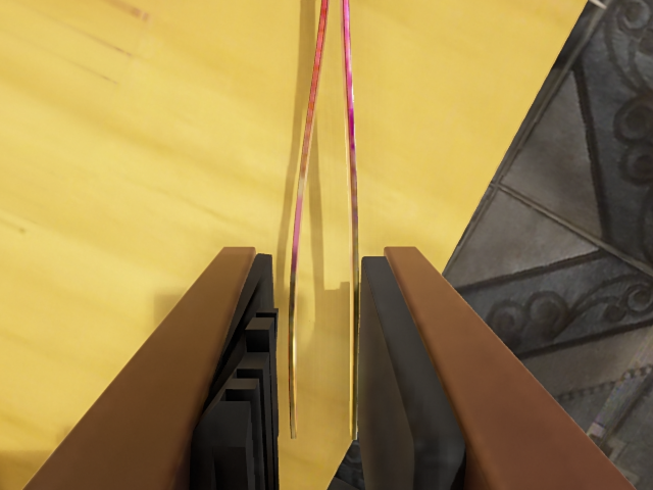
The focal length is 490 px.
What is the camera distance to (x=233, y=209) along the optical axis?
91 millimetres

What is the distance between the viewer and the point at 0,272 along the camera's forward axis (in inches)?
3.61

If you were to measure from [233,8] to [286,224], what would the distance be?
39 mm

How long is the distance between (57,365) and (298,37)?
0.077 metres

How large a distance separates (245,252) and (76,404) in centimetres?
6.2

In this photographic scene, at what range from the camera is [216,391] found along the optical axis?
0.035m

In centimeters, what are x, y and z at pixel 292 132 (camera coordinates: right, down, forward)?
(-0.6, -2.0, 8.8)

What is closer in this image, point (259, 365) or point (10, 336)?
point (259, 365)

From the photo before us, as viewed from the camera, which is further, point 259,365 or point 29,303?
point 29,303

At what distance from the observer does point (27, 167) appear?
0.089 m

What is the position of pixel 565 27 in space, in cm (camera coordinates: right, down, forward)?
(4.2, -3.8, 8.6)

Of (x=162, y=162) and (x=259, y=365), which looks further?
(x=162, y=162)

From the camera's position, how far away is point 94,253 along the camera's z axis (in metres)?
0.091

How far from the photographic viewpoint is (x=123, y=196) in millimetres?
90

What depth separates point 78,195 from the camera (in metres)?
0.090

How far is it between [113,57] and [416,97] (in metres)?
0.054

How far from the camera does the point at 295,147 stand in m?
0.089

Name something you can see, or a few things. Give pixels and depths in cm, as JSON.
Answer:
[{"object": "tweezers", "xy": [355, 316], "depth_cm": 6.2}]
